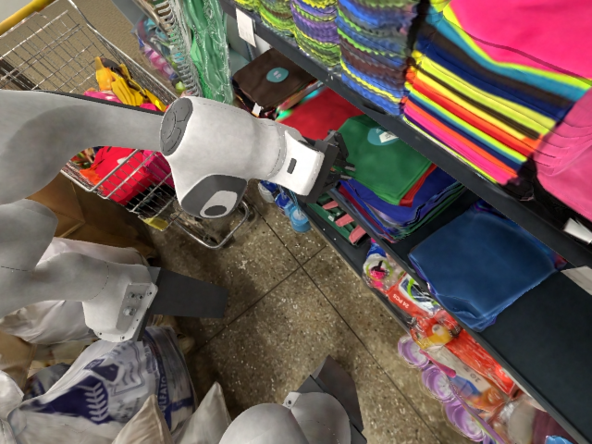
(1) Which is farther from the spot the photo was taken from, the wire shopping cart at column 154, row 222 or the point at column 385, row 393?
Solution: point at column 385, row 393
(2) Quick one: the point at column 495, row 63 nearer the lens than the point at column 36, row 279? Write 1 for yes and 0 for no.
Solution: 1
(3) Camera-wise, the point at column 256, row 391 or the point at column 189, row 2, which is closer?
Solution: point at column 189, row 2
